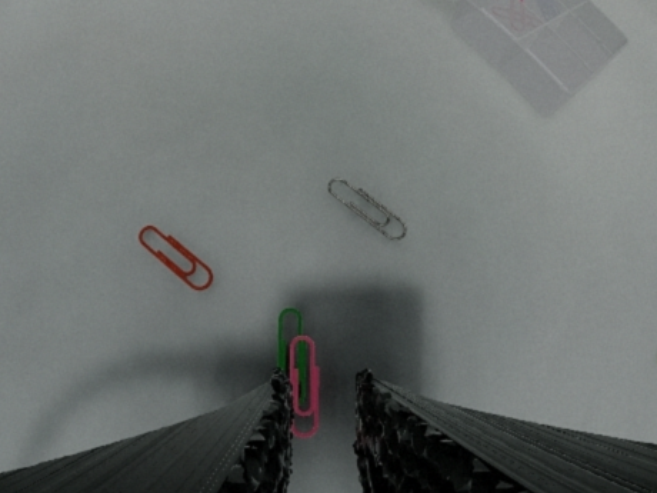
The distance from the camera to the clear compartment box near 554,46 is 14 cm.
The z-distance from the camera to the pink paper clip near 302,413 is 10 cm.
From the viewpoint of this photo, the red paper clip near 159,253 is 11 cm away.
